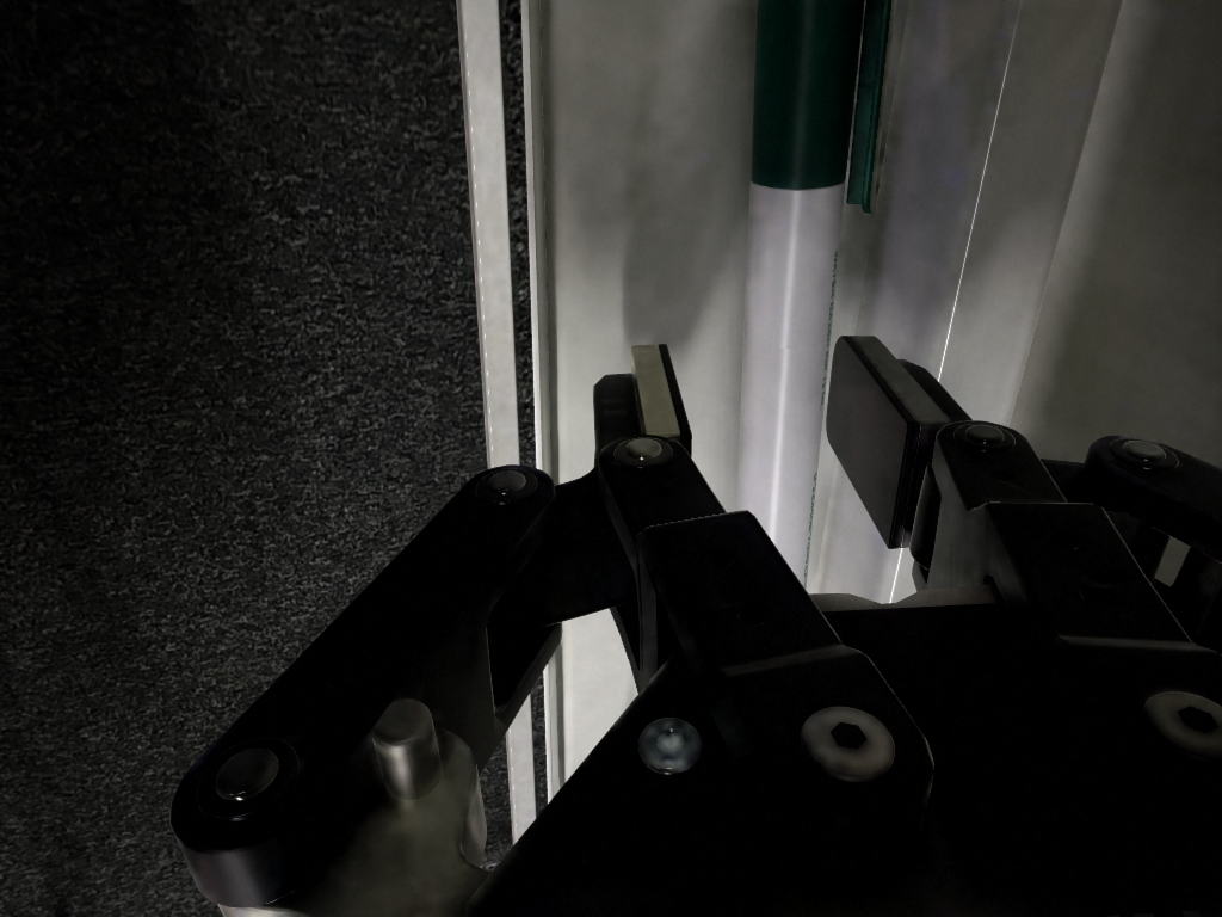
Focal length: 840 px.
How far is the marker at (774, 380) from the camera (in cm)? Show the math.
Physical span ≈ 1.7 cm
Endpoints: (742, 377), (825, 385)
Apparent span = √((825 − 742)² + (385 − 377)²) = 83 px
Distance from the camera = focal length × physical span ÷ apparent span = 840 × 1.7 ÷ 83 = 17.2 cm
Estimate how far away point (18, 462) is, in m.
0.761
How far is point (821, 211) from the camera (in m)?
0.150
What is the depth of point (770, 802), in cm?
6.0
